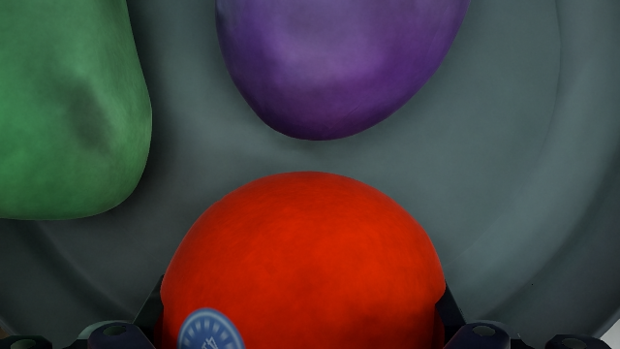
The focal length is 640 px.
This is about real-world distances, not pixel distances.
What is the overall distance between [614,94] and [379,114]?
0.096 m

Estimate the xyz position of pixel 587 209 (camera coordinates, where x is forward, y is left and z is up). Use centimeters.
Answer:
(22.6, -9.8, -1.2)

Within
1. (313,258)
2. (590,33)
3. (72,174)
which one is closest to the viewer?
(313,258)

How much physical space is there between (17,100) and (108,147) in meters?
0.026

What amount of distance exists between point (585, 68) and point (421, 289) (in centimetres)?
10.7

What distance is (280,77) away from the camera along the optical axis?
0.535ft

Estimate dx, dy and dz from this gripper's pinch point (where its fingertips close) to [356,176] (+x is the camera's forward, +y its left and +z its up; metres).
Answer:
(0.027, -0.019, 0.037)

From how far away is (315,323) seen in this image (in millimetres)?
144

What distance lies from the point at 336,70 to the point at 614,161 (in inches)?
4.67

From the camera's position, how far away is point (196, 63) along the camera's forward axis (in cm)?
21.6

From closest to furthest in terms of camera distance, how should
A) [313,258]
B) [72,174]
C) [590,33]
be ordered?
[313,258]
[72,174]
[590,33]

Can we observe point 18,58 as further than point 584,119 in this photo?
No

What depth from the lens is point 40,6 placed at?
16.5 centimetres

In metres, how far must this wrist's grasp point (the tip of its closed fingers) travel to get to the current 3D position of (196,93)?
0.077

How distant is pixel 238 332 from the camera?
0.145 metres

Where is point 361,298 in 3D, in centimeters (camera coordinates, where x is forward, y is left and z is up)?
(14.8, -1.2, -2.9)

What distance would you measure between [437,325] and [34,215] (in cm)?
11.1

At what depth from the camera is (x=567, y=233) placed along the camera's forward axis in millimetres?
229

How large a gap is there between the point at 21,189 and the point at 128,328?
0.049m

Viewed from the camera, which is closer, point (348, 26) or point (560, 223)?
point (348, 26)

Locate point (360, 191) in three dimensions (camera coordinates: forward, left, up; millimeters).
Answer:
(168, -13, -4)

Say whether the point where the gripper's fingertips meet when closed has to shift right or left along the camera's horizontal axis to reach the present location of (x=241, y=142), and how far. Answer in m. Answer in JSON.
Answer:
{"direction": "left", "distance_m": 0.021}

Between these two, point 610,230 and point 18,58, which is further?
point 610,230

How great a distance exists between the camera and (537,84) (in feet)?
0.717

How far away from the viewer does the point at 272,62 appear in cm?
16.1

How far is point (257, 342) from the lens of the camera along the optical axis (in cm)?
14.4

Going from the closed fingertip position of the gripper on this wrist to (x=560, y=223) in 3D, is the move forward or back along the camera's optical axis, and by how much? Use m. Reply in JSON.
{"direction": "forward", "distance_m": 0.030}
